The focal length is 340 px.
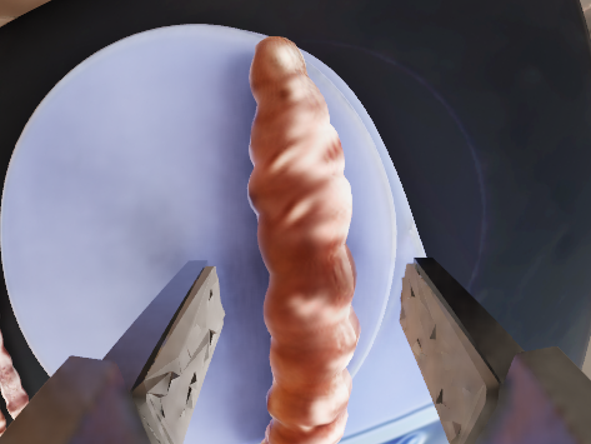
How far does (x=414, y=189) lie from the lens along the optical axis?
12.4cm

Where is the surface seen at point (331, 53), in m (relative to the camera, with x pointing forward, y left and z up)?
(0.121, -0.014, 0.067)

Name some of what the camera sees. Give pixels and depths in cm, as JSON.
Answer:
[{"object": "thick copper twist", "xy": [286, 146], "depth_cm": 6.6}]

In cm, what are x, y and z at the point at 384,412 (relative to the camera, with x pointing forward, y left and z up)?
(10.2, -3.2, -6.6)

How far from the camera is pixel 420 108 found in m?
0.12

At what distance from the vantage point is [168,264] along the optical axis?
0.09 meters

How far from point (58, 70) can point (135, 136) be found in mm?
95

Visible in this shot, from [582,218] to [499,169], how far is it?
0.06m

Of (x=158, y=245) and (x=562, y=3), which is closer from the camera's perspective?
(x=158, y=245)

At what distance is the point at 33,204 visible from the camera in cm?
8.7

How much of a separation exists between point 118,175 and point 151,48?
38mm

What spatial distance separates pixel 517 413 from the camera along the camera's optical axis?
1.07 inches

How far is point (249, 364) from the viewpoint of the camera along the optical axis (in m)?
0.09

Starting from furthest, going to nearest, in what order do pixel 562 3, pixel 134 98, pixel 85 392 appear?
pixel 562 3
pixel 134 98
pixel 85 392

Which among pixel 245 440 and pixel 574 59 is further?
pixel 574 59

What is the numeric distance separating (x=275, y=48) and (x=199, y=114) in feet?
0.09

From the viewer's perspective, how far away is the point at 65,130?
85mm

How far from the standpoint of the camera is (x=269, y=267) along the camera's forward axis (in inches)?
2.75
